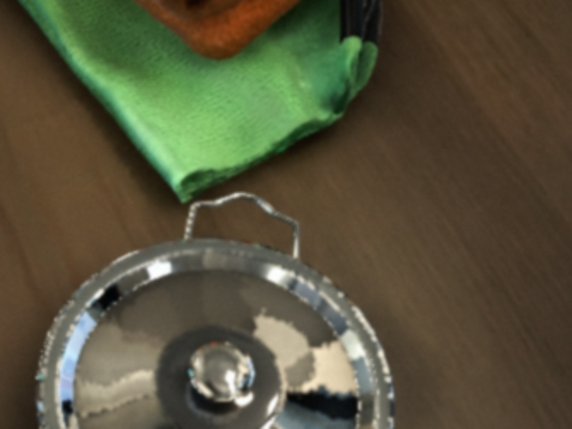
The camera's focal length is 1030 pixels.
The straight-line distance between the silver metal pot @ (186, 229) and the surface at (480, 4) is 194 millimeters.
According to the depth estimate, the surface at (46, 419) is 268 millimeters from the camera.
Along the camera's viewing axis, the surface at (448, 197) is 378 millimeters out.
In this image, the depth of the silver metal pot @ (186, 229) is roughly 320 millimeters.
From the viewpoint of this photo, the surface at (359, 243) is 359 millimeters away.
